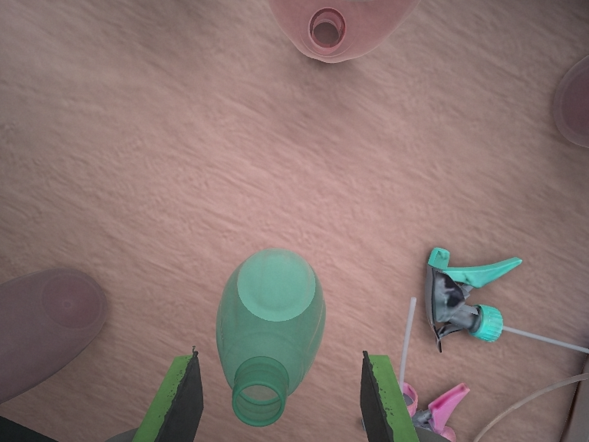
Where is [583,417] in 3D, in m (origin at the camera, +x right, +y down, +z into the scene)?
(0.281, 0.190, 0.288)

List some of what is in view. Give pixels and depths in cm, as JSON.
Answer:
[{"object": "pink sprayer", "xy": [425, 420], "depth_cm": 28.6}, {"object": "teal sprayer", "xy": [446, 302], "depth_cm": 26.0}, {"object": "teal empty bottle", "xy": [262, 341], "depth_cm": 15.8}, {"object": "cable", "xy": [476, 440], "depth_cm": 30.0}]

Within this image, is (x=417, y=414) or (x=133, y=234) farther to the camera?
(x=417, y=414)

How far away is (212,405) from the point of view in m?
0.305

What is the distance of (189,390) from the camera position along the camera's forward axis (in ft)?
0.314

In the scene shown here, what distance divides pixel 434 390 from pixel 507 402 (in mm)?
77

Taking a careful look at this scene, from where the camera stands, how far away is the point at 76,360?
295 millimetres

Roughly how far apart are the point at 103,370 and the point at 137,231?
0.497 ft

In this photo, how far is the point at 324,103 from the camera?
0.247m

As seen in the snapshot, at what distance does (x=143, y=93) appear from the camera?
0.245 metres

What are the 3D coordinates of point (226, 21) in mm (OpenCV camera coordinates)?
(-54, -157, 235)

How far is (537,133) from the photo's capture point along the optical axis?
0.822ft

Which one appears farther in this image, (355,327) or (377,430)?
(355,327)

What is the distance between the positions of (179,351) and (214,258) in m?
0.104

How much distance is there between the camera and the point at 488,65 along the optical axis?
0.240 metres

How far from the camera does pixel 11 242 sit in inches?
10.67

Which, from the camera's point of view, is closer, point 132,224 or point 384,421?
point 384,421

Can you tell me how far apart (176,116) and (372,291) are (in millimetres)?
234
